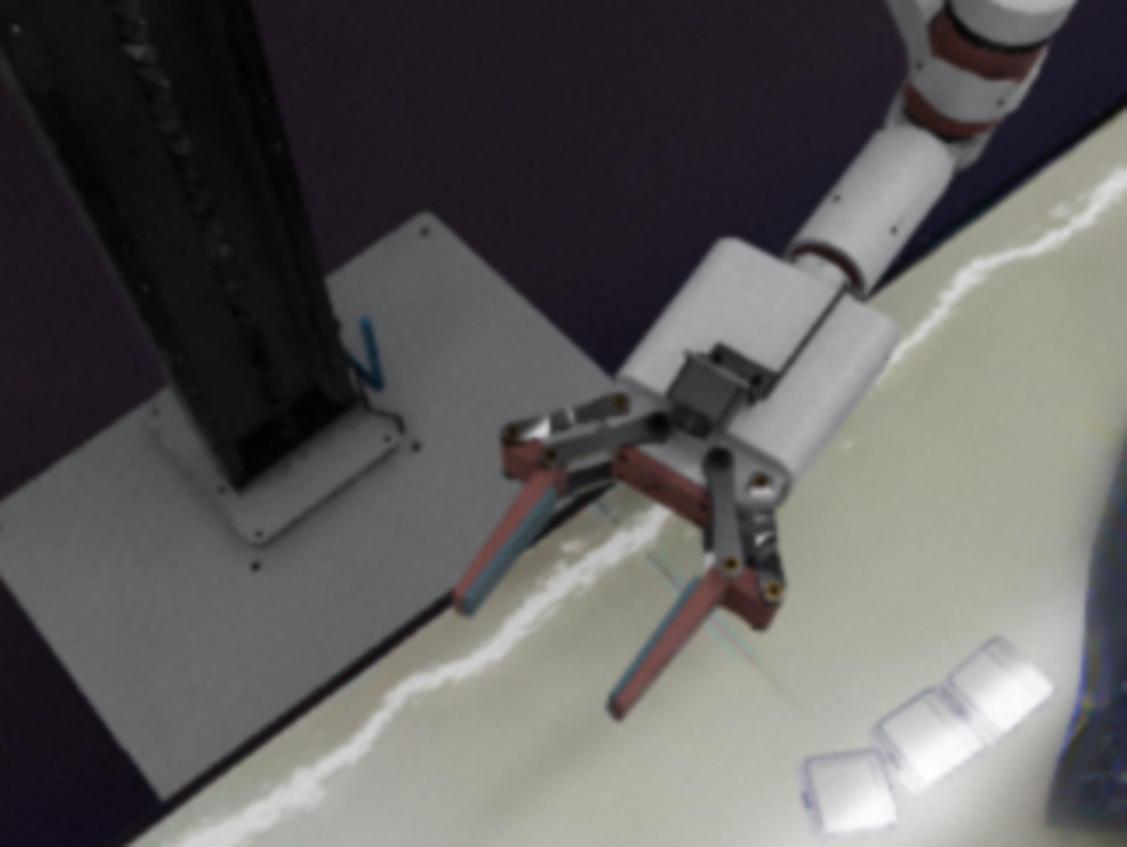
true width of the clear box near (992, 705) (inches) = 1.6
